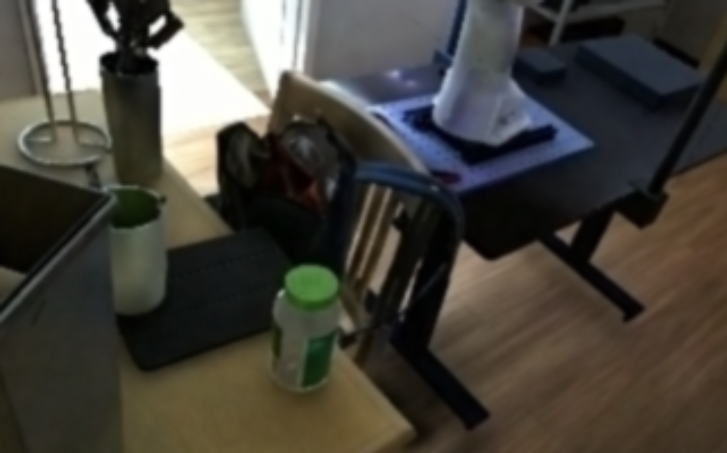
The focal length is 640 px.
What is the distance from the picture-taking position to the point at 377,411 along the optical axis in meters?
0.829

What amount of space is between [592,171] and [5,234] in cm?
112.5

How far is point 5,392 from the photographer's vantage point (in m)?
0.464

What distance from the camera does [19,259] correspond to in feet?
1.907

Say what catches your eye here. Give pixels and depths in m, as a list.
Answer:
- black bag [297,184]: 1.179 m
- metal container [137,98]: 1.014 m

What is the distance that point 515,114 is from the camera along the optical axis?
131.7 cm

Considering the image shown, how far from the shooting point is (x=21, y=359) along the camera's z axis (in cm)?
47.0

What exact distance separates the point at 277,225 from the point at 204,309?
19.5 cm

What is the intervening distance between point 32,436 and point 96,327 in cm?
9.3

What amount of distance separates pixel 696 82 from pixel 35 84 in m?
1.888

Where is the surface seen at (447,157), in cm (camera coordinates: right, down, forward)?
(17.4, -13.7, 128.1)

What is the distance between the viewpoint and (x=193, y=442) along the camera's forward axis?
0.768 meters

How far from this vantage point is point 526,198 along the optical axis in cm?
123.9

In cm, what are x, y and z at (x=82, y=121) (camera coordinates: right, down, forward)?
(-46.1, -17.4, 120.1)

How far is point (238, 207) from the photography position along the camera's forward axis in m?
1.075

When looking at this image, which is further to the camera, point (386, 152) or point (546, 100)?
point (546, 100)
